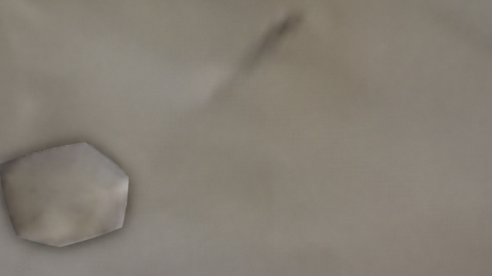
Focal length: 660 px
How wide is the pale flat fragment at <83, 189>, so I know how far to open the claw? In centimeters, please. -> I'd put it at 3.7 cm.
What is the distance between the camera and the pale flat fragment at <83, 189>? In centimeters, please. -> It's 19.3 cm away.
